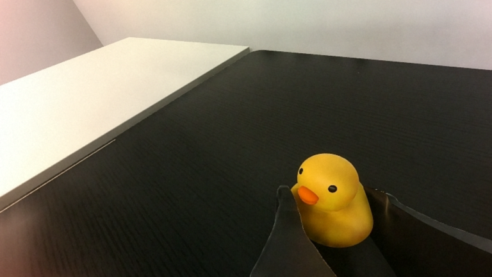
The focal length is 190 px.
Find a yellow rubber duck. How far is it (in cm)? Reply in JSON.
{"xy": [324, 206], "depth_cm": 8.7}
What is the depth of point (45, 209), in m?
0.19
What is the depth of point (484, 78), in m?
0.21
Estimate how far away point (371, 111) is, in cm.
20.9
